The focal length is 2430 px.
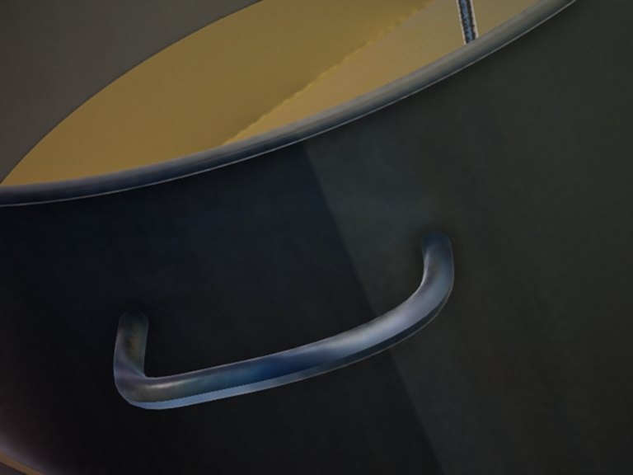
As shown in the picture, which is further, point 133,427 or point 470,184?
point 133,427

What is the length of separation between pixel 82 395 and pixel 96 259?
0.069 meters

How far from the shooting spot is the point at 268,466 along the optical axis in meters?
0.861

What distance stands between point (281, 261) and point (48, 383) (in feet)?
0.377

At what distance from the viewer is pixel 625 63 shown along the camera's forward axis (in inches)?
32.33

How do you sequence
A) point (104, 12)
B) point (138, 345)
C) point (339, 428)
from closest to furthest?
point (138, 345) < point (339, 428) < point (104, 12)

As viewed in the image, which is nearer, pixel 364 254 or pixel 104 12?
pixel 364 254

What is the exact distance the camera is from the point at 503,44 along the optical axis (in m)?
0.781

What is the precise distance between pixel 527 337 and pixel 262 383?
0.408ft

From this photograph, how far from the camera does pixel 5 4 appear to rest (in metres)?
1.124

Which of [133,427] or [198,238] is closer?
[198,238]

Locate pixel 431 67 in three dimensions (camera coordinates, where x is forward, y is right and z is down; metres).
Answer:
(0.780, 0.037, -0.055)

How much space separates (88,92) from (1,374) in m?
0.302

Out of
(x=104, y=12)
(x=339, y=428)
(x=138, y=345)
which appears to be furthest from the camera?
(x=104, y=12)

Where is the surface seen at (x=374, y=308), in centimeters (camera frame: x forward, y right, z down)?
(82.2, 2.0, 2.4)

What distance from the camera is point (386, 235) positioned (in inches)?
31.83

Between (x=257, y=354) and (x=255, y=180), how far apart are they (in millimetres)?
70

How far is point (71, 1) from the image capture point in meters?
1.149

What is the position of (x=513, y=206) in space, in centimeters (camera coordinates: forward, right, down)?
(81.7, 6.6, -1.0)

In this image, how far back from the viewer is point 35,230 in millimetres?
821

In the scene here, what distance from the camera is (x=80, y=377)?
861mm

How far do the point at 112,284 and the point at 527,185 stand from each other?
0.144 m

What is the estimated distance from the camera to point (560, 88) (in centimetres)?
80.8
